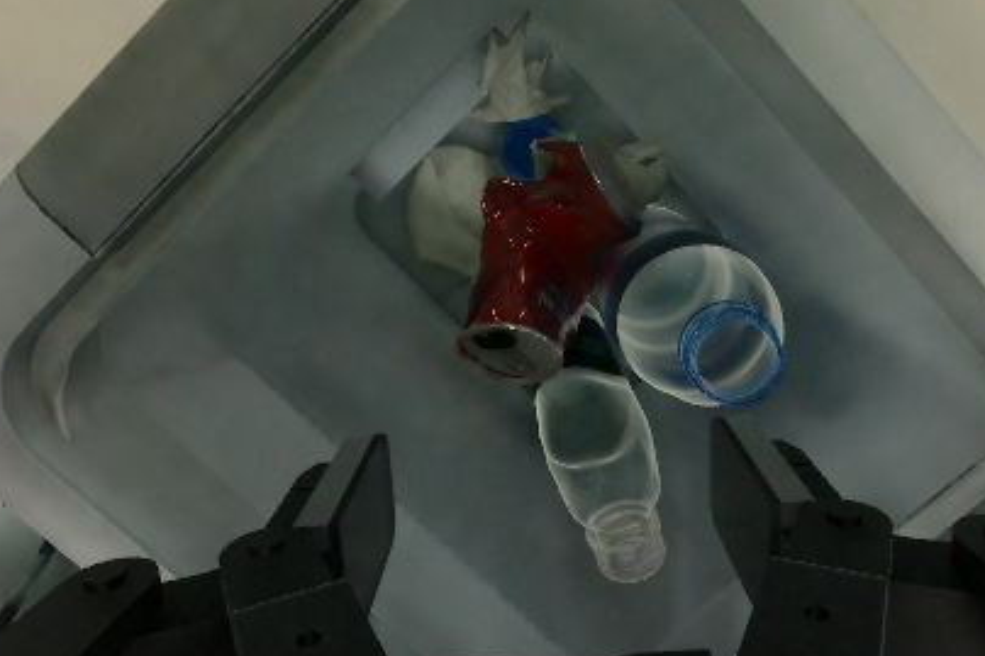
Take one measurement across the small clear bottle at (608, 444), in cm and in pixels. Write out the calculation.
Real span ≈ 5.1 cm
Endpoints: (551, 471), (648, 426)
Span in the image = sqrt((648 - 551)^2 + (471 - 426)^2) = 107 px
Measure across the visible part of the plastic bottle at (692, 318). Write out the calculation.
Real span ≈ 7.2 cm
Endpoints: (657, 389), (731, 241)
Span in the image = sqrt((731 - 657)^2 + (389 - 241)^2) = 165 px
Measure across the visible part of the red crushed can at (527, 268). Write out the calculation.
Real span ≈ 12.8 cm
Endpoints: (473, 364), (601, 141)
Span in the image = sqrt((601 - 473)^2 + (364 - 141)^2) = 257 px
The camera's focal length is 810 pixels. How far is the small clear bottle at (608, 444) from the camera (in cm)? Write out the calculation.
Distance = focal length * real span / span in the image = 810 * 5.1 / 107 = 38.6 cm
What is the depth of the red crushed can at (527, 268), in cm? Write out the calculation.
Distance = focal length * real span / span in the image = 810 * 12.8 / 257 = 40.3 cm
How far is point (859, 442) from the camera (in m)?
0.313
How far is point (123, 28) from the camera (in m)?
0.457
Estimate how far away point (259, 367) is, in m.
0.261
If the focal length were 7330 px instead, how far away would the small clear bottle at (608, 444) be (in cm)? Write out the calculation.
Distance = focal length * real span / span in the image = 7330 * 5.1 / 107 = 349.4 cm
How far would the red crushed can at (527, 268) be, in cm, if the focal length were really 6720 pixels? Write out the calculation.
Distance = focal length * real span / span in the image = 6720 * 12.8 / 257 = 334.7 cm
